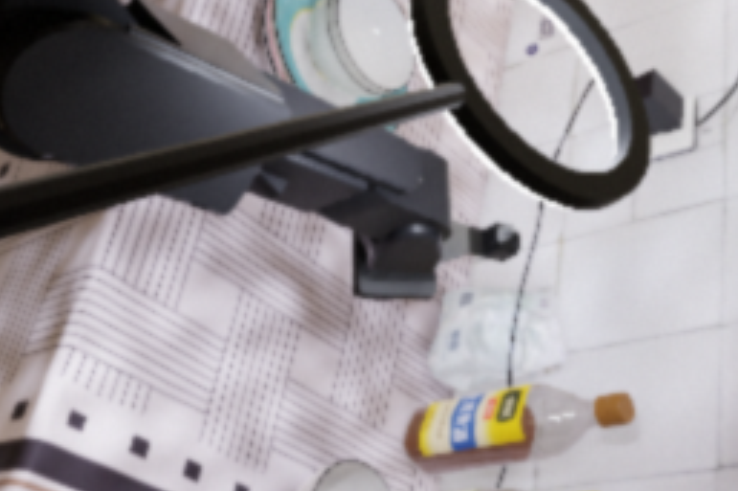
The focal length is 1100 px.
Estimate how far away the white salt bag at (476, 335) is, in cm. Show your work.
Real size ≈ 14.4 cm
Edge pixels: (431, 347), (558, 315)
Size in the image = √((558 − 431)² + (347 − 315)²) = 131 px
Distance = focal length × real size ÷ size in the image = 1100 × 14.4 ÷ 131 = 120.9 cm
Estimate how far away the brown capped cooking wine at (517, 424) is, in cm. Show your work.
Real size ≈ 7.4 cm
Edge pixels: (511, 387), (524, 462)
Size in the image = √((524 − 511)² + (462 − 387)²) = 76 px
Distance = focal length × real size ÷ size in the image = 1100 × 7.4 ÷ 76 = 107.1 cm
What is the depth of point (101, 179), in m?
0.282
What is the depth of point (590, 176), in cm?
55.8
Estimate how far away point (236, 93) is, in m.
0.632
